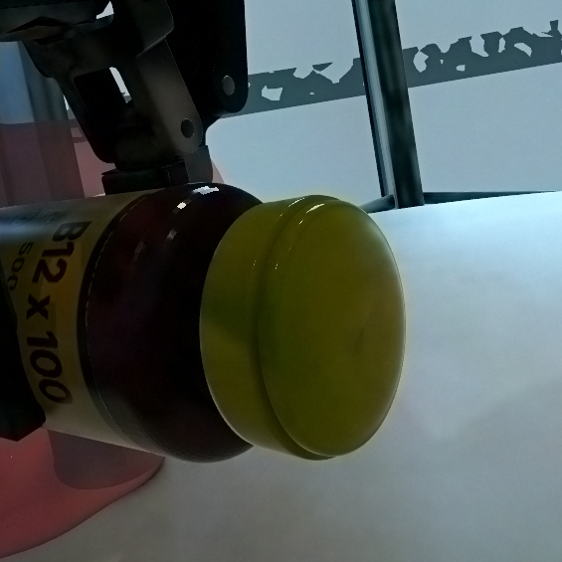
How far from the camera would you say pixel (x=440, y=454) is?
332 millimeters

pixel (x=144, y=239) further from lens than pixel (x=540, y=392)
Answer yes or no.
no

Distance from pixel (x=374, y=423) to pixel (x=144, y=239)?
46 millimeters

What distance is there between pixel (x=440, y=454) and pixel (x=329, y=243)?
247 millimeters

